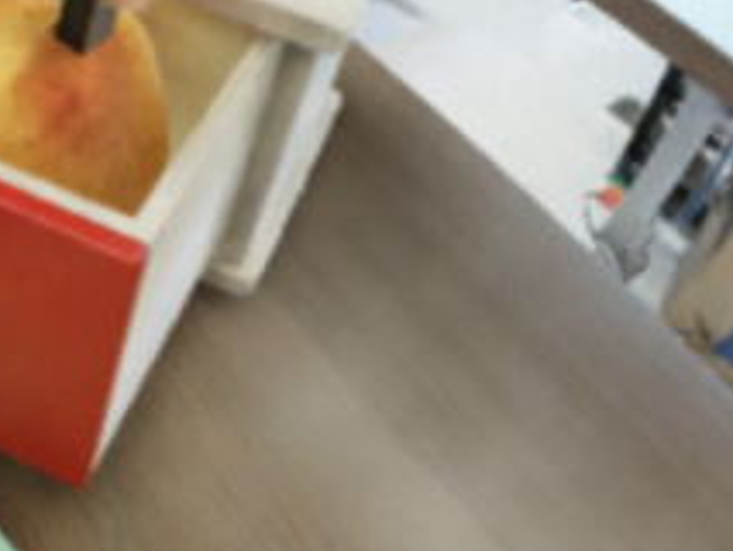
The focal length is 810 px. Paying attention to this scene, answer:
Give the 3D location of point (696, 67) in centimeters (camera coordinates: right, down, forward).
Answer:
(12.1, -6.9, 27.0)

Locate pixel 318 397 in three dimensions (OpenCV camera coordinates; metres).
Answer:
(-0.015, 0.040, 0.265)

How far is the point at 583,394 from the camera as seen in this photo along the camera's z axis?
31.2 centimetres

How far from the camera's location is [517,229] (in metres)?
0.376

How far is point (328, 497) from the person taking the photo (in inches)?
9.44

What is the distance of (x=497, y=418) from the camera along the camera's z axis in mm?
287

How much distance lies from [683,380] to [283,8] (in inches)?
9.44

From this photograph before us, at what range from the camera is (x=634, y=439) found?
12.00 inches

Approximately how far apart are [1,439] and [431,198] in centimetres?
22.9

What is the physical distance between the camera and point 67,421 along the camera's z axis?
0.179 meters

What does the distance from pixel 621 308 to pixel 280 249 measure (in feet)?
0.527

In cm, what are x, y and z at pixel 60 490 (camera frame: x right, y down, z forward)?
(-8.1, 6.1, 20.7)

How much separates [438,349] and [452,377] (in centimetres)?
1.3

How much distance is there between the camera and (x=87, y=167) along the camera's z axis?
6.72 inches

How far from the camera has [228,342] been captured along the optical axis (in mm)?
267

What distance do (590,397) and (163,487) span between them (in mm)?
171

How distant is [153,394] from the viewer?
0.792ft
